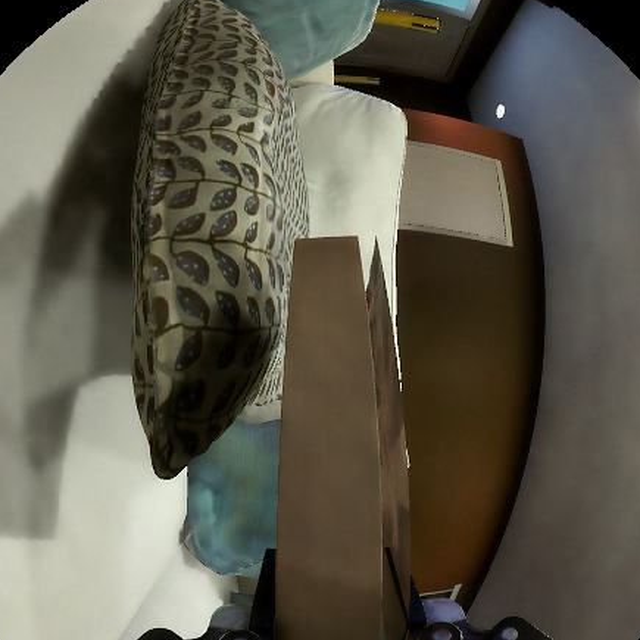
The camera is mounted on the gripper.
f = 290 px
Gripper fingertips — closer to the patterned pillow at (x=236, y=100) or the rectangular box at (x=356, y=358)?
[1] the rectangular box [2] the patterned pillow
[1]
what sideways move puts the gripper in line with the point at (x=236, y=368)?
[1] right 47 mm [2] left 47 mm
[2]
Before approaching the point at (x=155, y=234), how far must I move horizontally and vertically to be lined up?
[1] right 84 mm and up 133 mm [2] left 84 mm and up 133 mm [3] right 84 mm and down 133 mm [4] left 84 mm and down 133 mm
[2]
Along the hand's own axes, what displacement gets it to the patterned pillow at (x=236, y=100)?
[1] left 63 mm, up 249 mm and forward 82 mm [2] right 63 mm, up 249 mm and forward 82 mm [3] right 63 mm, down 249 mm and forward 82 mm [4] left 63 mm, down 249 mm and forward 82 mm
[1]
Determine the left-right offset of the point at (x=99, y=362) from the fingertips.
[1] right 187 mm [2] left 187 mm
[2]
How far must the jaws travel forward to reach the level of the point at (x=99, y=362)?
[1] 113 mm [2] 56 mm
[1]
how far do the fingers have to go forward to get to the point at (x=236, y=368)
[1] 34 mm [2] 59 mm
[2]
